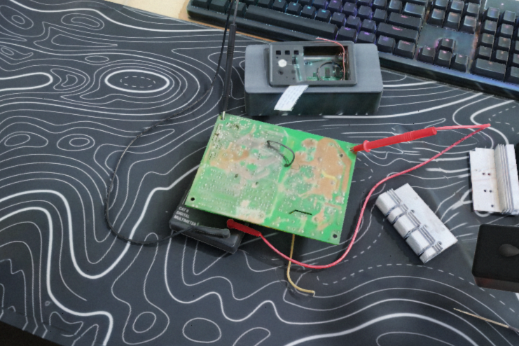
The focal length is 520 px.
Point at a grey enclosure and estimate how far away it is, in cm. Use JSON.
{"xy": [275, 64], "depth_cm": 57.7}
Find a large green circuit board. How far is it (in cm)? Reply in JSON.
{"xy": [248, 165], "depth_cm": 50.9}
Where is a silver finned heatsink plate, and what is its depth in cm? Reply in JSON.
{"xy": [500, 180], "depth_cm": 53.9}
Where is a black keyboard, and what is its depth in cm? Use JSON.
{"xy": [365, 7], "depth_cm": 65.0}
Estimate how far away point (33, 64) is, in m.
0.646
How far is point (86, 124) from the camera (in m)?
0.597
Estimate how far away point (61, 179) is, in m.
0.559
